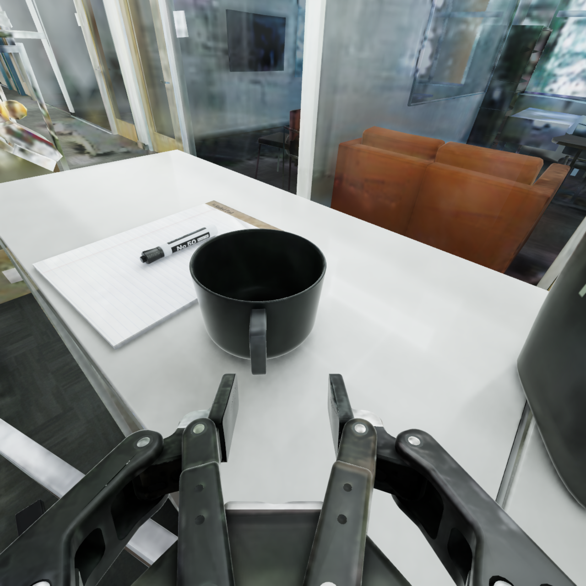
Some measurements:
Relative to the camera, the marker seen at (192, 241) sits at a depth of 0.441 m.
By my estimate, the black mug seen at (254, 290) is 0.373 m from the camera.
Measured from the camera, the spot at (297, 576) is 0.071 m away.
The direct distance between the black mug seen at (254, 290) and the marker seen at (192, 241) works out to 0.141 m.
The distance from the camera to the spot at (507, 398) is 0.280 m.
